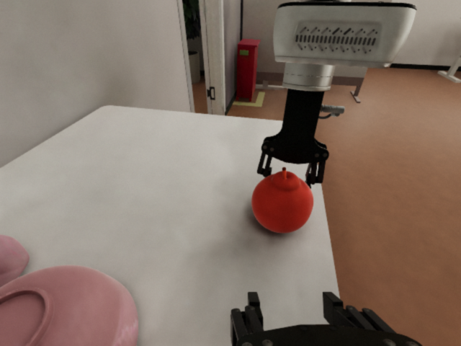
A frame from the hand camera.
remaining stroke from the gripper tips to the red round toy near column 276, row 199 = 9.1 centimeters
TCP delta to the spot at column 147, row 166 = 20.4 centimeters to the left; 14.5 centimeters up; 24.2 centimeters forward
wrist-cam gripper alignment to the spot at column 252, row 190 = 0.7 centimeters to the left; 9.7 centimeters up
